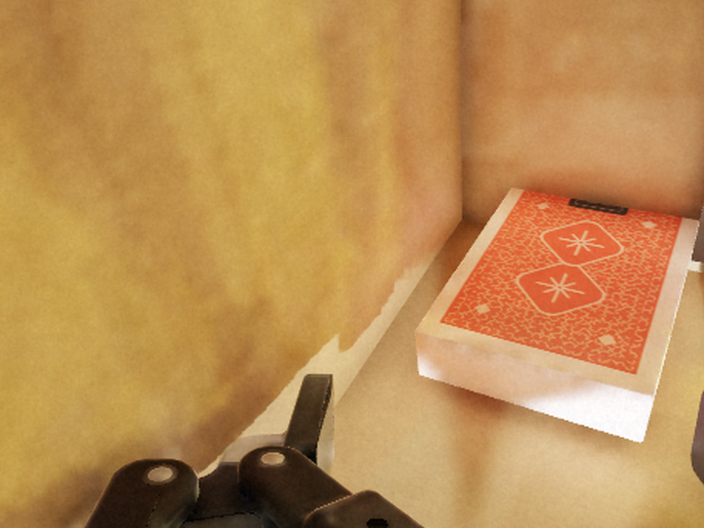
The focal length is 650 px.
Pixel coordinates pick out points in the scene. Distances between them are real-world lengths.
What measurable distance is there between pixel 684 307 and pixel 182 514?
18.2cm

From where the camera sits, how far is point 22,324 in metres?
0.10

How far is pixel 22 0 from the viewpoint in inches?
3.45

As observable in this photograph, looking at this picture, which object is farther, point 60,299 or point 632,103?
point 632,103

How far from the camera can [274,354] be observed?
159 millimetres

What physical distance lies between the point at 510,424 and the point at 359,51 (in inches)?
4.38

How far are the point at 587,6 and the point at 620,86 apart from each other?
0.03 meters

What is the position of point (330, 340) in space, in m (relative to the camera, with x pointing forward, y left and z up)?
(0.184, 0.006, -0.022)

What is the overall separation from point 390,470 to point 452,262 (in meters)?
0.10

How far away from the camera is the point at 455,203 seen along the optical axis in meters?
0.26

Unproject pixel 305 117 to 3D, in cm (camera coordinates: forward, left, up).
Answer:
(15.1, 1.1, 3.3)

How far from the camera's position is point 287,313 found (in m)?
0.16

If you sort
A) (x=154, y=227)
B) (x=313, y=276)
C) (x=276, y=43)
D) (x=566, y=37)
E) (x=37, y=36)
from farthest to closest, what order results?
(x=566, y=37), (x=313, y=276), (x=276, y=43), (x=154, y=227), (x=37, y=36)

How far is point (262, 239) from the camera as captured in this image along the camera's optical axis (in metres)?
0.14

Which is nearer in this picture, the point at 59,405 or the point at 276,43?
the point at 59,405

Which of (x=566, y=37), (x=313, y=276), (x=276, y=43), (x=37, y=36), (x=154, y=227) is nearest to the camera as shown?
(x=37, y=36)

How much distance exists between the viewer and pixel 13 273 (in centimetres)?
9.4

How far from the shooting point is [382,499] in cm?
9.4

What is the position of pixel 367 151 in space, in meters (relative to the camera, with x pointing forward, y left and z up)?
(0.182, -0.004, 0.031)

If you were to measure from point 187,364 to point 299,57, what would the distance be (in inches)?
2.76

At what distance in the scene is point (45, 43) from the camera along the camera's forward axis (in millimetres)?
92

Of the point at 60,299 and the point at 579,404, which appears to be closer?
the point at 60,299
